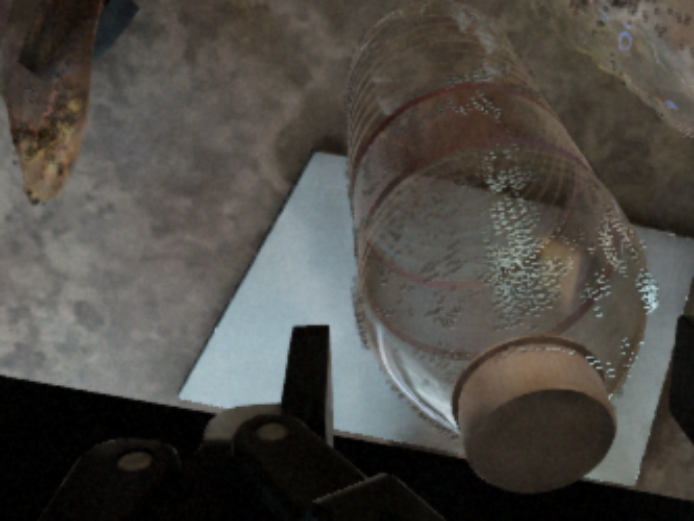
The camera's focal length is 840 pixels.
Can you tell how far the clear plastic bottle at column 530, row 236 is from the camera?
Answer:
0.163m
More than 0.5m between the camera and the surface at column 101, row 415? Reply YES or NO.
Answer:
NO
What's farther from the viewpoint: the surface at column 84, row 517 or the surface at column 184, row 288?
Answer:
The surface at column 184, row 288
Quick one: depth of the surface at column 530, row 59?
Answer:
0.319m
Can you tell if the surface at column 226, row 217 is more than 0.2m away from the camera? Reply YES or NO.
Answer:
YES
Which is at a greater distance from the camera, the surface at column 682, row 334 or the surface at column 340, row 136?
Answer:
The surface at column 340, row 136
